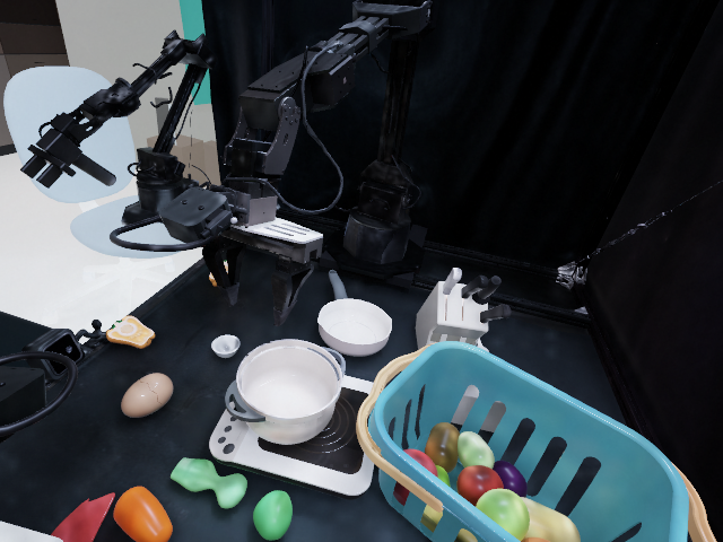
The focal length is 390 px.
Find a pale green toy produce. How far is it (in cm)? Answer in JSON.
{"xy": [477, 452], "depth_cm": 41.7}
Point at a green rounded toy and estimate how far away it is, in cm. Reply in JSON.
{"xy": [272, 523], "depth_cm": 35.4}
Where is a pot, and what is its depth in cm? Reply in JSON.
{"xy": [292, 392], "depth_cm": 47.7}
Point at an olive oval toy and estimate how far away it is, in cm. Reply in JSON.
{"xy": [445, 442], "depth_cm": 43.6}
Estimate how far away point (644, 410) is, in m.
0.537
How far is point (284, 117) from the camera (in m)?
0.374
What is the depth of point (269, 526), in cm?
35.4
